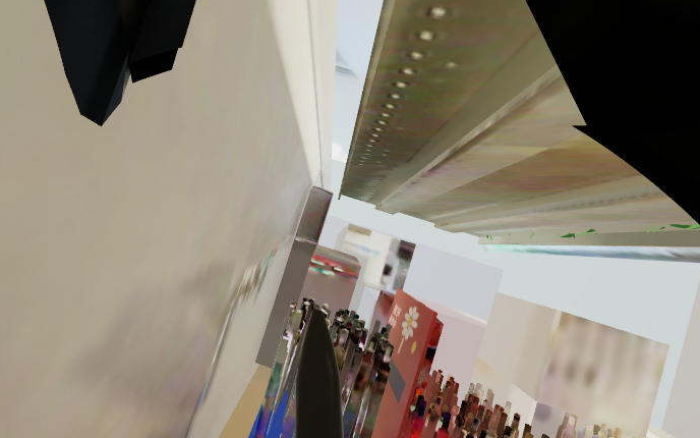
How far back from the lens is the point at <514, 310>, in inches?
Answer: Approx. 19.7 inches
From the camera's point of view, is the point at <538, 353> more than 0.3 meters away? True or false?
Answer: True
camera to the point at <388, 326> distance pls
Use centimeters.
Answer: Approx. 34.5 centimeters
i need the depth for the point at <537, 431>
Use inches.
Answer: Approx. 15.8 inches
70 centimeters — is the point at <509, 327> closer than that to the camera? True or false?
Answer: True
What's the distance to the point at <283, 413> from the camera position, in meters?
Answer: Approx. 0.296 meters
